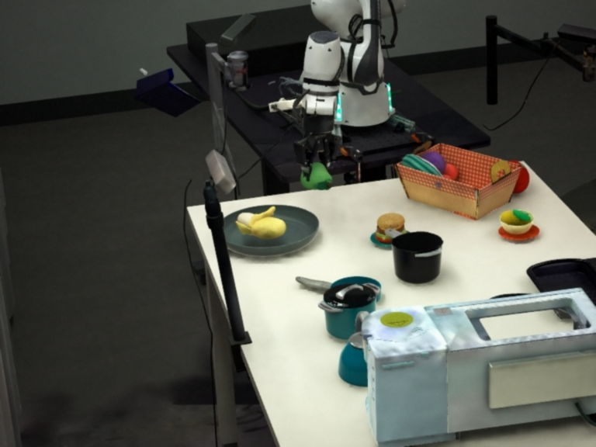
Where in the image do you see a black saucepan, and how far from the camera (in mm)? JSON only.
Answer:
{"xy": [414, 247], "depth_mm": 3490}

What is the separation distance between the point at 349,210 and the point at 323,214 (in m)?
0.069

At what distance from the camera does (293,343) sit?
320.4 cm

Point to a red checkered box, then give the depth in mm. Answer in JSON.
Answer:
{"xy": [489, 178], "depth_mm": 3830}

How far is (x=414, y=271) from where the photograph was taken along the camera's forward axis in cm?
339.6

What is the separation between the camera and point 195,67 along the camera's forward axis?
4767mm

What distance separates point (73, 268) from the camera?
211.59 inches

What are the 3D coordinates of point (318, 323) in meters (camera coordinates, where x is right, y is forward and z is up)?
(0.045, 3.280, -0.216)

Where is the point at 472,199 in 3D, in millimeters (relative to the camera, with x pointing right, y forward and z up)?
(426, 3686, 58)

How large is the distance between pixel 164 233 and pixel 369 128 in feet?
5.276

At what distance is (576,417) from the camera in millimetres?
2881

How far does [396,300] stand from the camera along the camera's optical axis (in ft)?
11.008

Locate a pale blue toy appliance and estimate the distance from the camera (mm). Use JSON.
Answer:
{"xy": [535, 345], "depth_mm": 2755}

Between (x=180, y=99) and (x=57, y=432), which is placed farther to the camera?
(x=180, y=99)

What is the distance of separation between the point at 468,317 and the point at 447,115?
1487 millimetres

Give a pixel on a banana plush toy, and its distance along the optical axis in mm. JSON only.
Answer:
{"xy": [259, 223], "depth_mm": 3588}

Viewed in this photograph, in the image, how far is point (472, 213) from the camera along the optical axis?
12.189 feet

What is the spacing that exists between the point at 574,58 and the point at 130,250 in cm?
205.9

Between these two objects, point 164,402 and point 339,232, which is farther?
point 164,402

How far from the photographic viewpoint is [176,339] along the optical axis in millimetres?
4849

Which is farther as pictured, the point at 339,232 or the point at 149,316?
the point at 149,316

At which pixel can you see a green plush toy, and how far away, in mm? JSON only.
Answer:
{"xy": [316, 183], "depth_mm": 3659}
